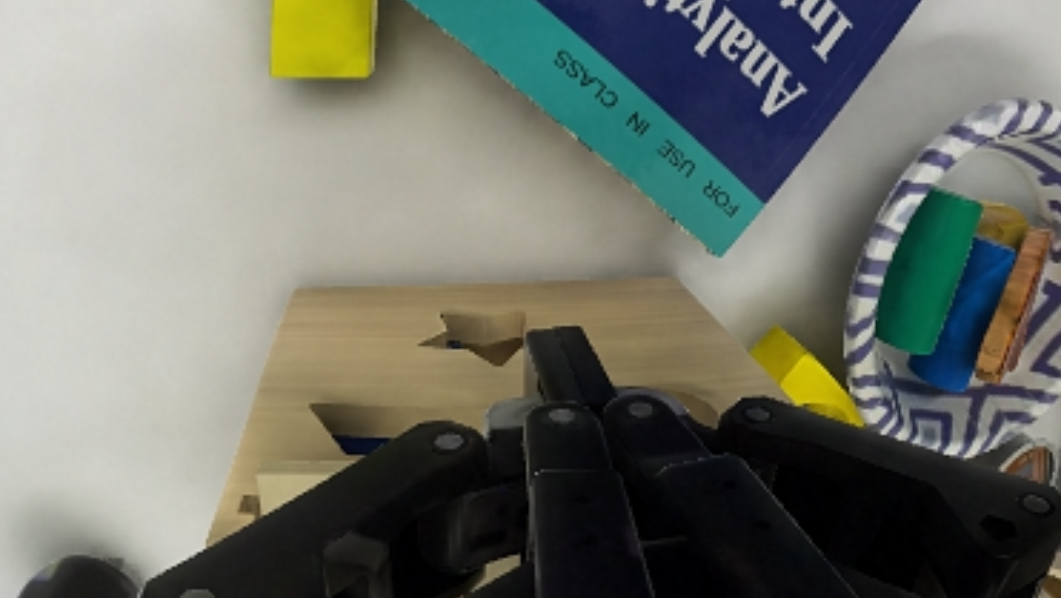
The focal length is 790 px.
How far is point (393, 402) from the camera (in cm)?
19.3
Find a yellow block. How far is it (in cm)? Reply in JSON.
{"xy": [333, 32], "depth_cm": 22.5}
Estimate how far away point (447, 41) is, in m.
0.26
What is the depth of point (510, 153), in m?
0.27
